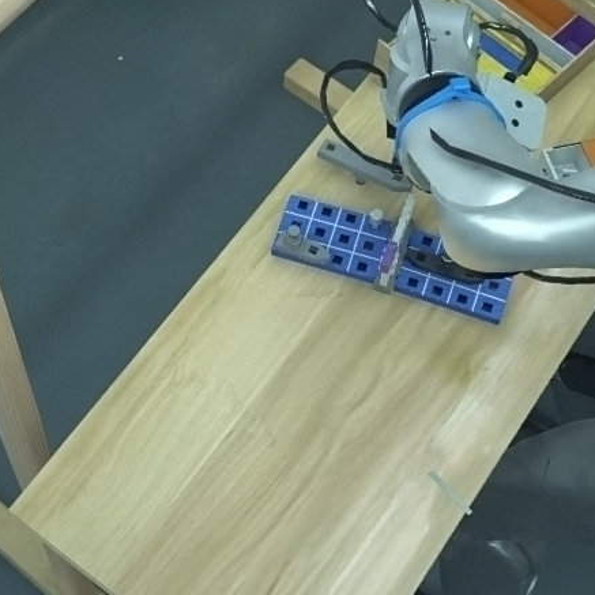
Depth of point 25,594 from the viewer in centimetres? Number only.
165.1

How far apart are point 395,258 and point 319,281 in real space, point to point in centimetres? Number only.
8.0

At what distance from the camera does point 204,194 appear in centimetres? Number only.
193.9

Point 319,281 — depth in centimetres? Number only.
112.0

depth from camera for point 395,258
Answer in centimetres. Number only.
107.4

